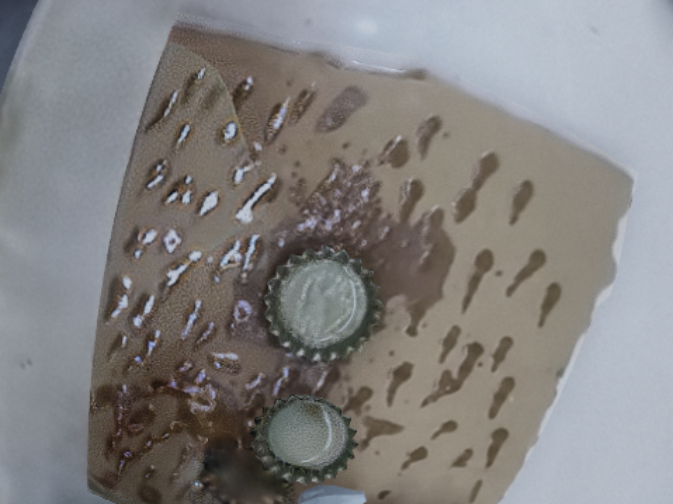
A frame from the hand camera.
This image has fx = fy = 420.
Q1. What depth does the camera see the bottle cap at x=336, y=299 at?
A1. 11.2 centimetres.

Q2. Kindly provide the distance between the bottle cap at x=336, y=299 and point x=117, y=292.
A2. 6.7 centimetres.

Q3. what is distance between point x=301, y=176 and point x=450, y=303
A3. 5.5 centimetres.

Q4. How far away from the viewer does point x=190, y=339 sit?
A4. 11.7 centimetres.

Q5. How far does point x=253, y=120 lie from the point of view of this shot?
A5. 11.1 centimetres.

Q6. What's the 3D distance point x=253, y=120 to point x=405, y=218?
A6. 5.0 centimetres.

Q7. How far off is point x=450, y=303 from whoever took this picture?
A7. 11.7 centimetres.

